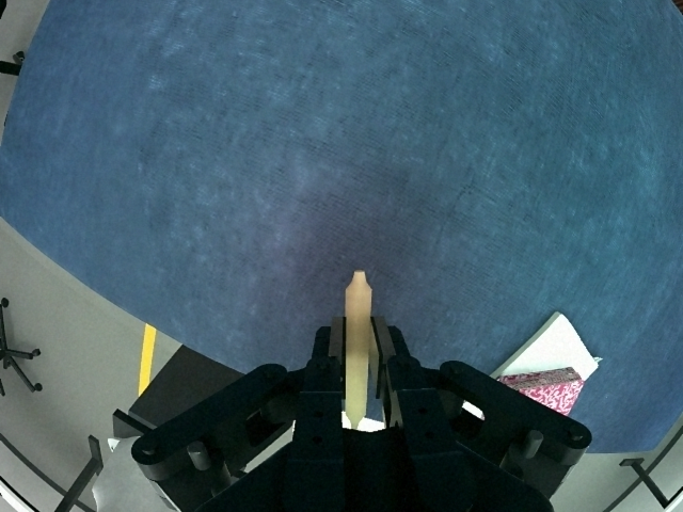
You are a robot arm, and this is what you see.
### From this vantage point, how far off is the spot at pixel (195, 275)?
[A] 64 mm
[B] 113 mm
[C] 199 mm
C

### Let me know the depth of the spot at pixel (266, 243).
[A] 89 mm
[B] 41 mm
[C] 19 mm
[D] 193 mm
D

### The spot at pixel (211, 415): less than 45 mm from camera?
[A] No
[B] Yes
A

